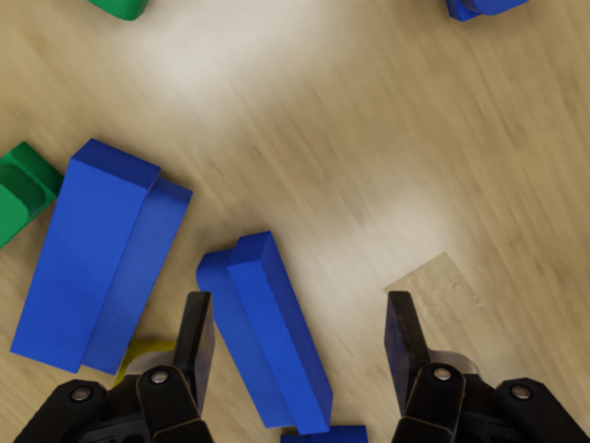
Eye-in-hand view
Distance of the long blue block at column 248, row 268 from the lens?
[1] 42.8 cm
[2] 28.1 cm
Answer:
2
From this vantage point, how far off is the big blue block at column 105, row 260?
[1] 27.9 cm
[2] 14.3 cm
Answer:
1
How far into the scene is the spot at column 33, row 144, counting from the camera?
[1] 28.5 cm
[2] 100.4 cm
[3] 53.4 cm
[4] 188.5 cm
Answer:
1
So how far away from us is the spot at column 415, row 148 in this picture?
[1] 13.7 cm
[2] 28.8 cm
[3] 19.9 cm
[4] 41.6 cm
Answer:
2
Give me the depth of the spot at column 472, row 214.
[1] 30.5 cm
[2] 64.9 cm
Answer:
1
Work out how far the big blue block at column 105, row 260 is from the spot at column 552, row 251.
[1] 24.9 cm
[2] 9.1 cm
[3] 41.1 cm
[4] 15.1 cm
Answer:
1
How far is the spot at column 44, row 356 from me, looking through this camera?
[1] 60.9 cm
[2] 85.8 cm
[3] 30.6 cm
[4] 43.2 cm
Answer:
3
